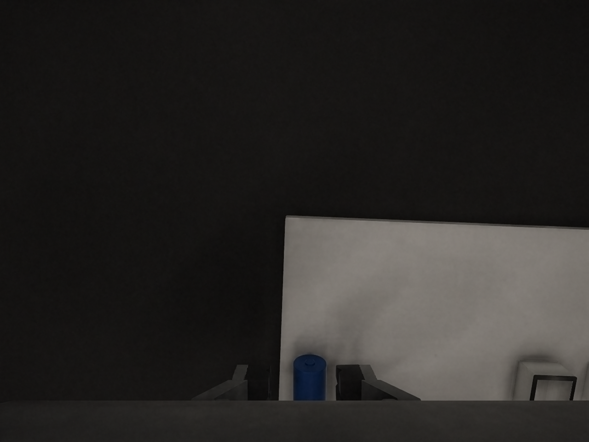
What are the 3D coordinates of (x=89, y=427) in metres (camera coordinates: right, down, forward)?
(-0.054, 0.055, 0.101)

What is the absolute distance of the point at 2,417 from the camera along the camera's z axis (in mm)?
106

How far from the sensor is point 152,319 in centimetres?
18.3

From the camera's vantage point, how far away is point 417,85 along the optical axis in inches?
6.42

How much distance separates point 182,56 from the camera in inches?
6.36

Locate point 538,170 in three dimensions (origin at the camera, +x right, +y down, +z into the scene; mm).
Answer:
(108, -22, 169)

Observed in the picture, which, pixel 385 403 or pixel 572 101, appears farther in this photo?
pixel 572 101

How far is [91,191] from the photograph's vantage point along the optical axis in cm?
17.2

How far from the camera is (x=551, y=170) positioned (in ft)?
0.555

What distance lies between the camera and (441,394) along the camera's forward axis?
181 millimetres

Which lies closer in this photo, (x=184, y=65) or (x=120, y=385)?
(x=184, y=65)

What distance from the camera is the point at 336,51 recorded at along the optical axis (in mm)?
161

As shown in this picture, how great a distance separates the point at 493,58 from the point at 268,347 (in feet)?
0.535

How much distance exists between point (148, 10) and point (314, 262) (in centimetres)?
12.7

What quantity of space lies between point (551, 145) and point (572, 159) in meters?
0.012

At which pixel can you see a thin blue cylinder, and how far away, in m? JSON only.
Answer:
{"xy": [313, 365], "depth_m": 0.169}

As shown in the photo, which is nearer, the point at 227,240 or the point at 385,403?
the point at 385,403

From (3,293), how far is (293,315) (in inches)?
5.42
